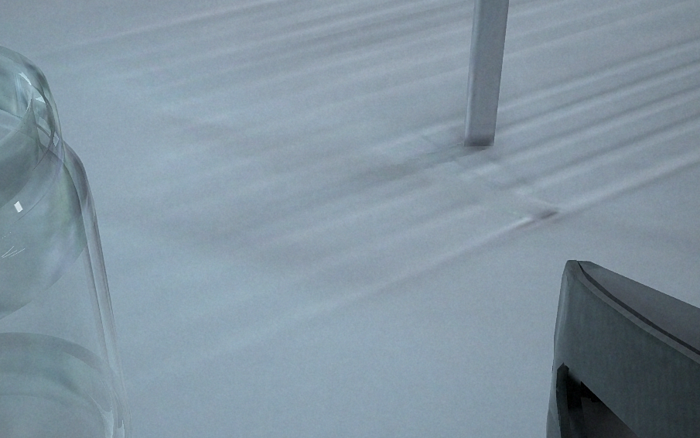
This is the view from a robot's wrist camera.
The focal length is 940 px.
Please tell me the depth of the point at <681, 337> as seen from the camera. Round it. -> 7 cm.
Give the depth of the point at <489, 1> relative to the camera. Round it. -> 35 cm.
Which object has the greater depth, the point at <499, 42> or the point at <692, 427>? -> The point at <499, 42>.
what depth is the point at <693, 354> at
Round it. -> 6 cm.
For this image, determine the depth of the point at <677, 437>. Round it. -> 7 cm.
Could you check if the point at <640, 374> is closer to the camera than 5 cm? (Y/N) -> N.
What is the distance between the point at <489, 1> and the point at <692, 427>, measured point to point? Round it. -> 31 cm.
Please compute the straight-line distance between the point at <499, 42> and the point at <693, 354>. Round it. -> 31 cm.
